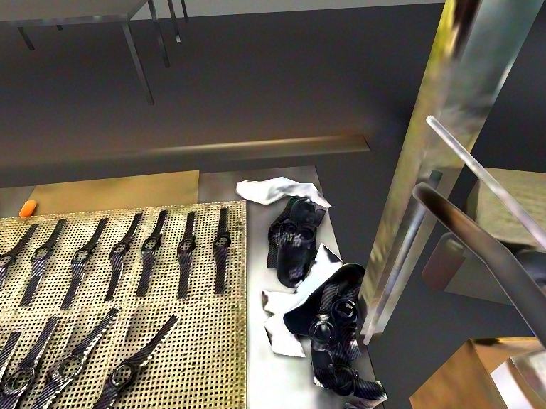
Taking the striped watch strap at column 109, row 385 as the closer one, how much farther is the cardboard sheet at column 61, row 194?
[A] 92 millimeters
[B] 174 millimeters
[C] 48 millimeters
[D] 329 millimeters
=> [D] 329 millimeters
the camera and the point at column 402, row 167 more than 600 millimeters apart?
[A] No
[B] Yes
=> [A] No
Out of the point at column 396, row 286 and the point at column 298, row 311, which one is the farther away?
[A] the point at column 298, row 311
[B] the point at column 396, row 286
=> [A] the point at column 298, row 311
What's the camera's distance to the point at column 260, row 270?
[A] 367 millimeters
[B] 591 millimeters
=> [B] 591 millimeters
In terms of depth, which comes first from the camera: the point at column 184, row 232 or the point at column 264, row 321?
[A] the point at column 184, row 232
[B] the point at column 264, row 321
=> [B] the point at column 264, row 321
I'd like the distance from the camera to the point at column 72, row 385.
[A] 273 millimeters
[B] 449 millimeters
=> [B] 449 millimeters
